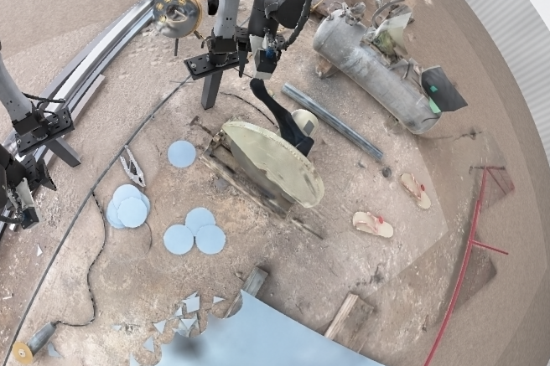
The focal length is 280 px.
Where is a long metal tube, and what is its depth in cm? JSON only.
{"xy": [82, 104], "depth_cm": 104.6}
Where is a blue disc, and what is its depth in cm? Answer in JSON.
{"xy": [210, 239], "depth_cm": 106.6}
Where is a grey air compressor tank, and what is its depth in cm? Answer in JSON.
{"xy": [397, 85], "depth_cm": 114.4}
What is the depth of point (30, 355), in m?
0.710
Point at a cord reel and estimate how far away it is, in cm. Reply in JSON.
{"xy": [186, 7], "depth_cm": 105.4}
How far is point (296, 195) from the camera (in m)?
0.873
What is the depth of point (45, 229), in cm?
93.0
